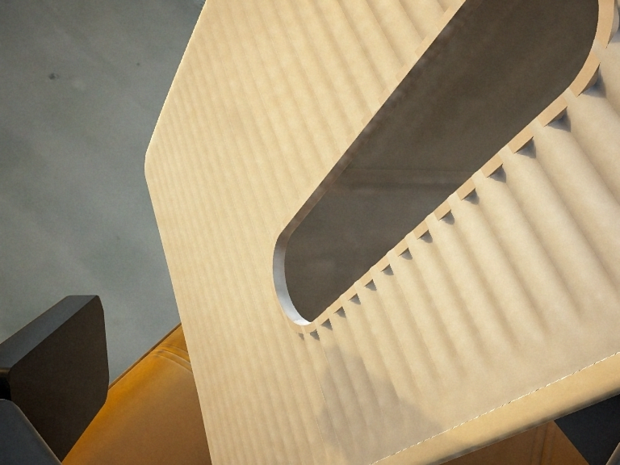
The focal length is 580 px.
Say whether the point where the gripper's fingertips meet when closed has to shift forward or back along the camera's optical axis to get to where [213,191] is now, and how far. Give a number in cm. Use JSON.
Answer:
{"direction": "forward", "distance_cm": 5.4}

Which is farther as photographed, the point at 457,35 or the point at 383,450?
the point at 457,35

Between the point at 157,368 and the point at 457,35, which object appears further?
the point at 157,368

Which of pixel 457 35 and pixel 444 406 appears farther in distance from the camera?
pixel 457 35

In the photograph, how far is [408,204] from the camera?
34.4 cm

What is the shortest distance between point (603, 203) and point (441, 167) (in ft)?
0.936

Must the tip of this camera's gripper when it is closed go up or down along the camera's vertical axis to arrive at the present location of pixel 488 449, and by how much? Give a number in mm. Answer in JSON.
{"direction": "down", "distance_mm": 131}

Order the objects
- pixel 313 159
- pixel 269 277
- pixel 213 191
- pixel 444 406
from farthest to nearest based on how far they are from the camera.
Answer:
pixel 213 191 → pixel 269 277 → pixel 313 159 → pixel 444 406

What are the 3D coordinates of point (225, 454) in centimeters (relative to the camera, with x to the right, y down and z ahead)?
(-2.7, 7.0, 18.5)

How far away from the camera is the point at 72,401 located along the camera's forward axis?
99 mm

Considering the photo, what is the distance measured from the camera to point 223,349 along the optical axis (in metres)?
0.183

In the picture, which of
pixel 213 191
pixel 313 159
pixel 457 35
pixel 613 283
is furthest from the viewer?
pixel 457 35

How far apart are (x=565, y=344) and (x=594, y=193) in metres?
0.022

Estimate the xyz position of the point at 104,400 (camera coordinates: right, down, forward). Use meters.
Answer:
(-0.041, 0.033, 0.116)

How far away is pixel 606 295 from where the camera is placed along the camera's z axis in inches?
3.11

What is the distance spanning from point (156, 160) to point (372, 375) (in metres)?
0.145

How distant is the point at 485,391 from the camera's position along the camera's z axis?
0.096 metres

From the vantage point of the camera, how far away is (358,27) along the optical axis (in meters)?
0.120

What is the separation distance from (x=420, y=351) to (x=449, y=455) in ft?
0.061

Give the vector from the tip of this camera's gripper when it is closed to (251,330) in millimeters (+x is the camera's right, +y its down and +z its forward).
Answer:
(-19, 9, 38)

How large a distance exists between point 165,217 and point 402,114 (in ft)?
0.444

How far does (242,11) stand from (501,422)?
12.9cm

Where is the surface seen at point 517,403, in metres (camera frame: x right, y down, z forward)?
(0.032, 0.026, 0.090)

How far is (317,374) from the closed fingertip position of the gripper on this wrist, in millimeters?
16

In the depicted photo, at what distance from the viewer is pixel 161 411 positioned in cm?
32.7

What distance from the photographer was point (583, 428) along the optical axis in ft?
0.317

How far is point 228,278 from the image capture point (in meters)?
0.177
